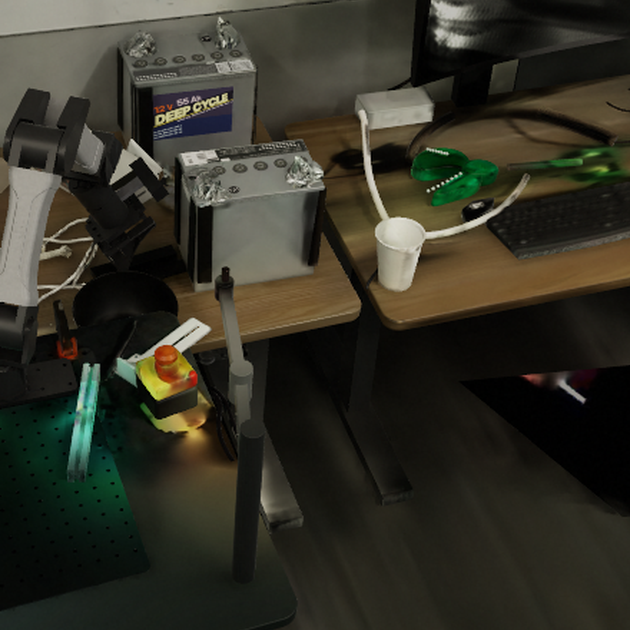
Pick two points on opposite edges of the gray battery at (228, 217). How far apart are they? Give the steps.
Physical span ≈ 27.7 cm
Opposite edges: (174, 224), (325, 206)
Span in the image = √((325 - 174)² + (224 - 206)²) = 152 px
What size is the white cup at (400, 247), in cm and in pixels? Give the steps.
Physical span ≈ 13.1 cm
Opposite edges: (400, 217), (400, 290)
Span in the image = 290 - 217 = 73 px
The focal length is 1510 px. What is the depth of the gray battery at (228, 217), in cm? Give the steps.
Distance = focal length · physical span / span in the image = 1510 · 27.7 / 152 = 275.2 cm
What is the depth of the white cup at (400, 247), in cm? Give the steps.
Distance = focal length · physical span / span in the image = 1510 · 13.1 / 73 = 271.0 cm
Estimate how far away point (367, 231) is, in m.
2.822
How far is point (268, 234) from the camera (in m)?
2.610
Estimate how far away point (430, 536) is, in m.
3.061
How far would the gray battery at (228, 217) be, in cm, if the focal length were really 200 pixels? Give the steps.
Distance = focal length · physical span / span in the image = 200 · 27.7 / 152 = 36.4 cm
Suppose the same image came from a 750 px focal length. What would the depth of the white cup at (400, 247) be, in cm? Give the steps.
Distance = focal length · physical span / span in the image = 750 · 13.1 / 73 = 134.6 cm
